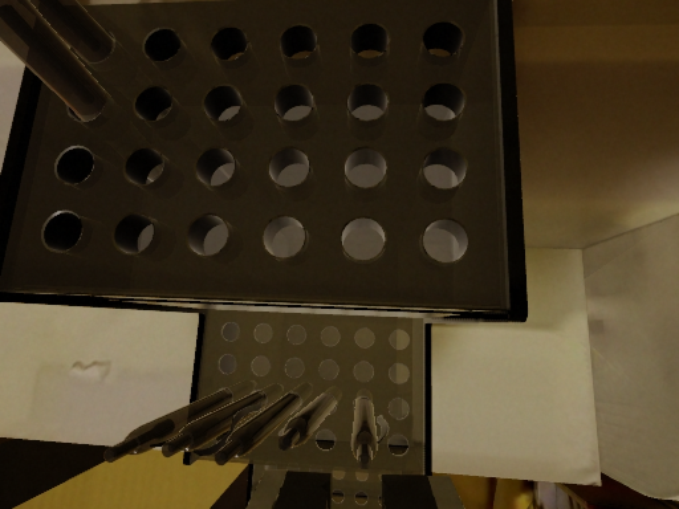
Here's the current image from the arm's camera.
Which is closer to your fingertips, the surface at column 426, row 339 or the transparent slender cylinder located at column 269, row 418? The transparent slender cylinder located at column 269, row 418.
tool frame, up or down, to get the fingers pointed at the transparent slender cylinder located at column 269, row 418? Down.
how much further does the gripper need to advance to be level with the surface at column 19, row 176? About 1.0 centimeters.
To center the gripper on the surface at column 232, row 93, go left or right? Left.
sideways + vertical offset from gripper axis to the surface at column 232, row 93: Left 3.6 centimeters, up 10.5 centimeters.
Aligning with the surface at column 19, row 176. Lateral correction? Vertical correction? Left 9.5 centimeters, up 7.9 centimeters.
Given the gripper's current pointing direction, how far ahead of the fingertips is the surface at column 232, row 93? About 1.7 centimeters.
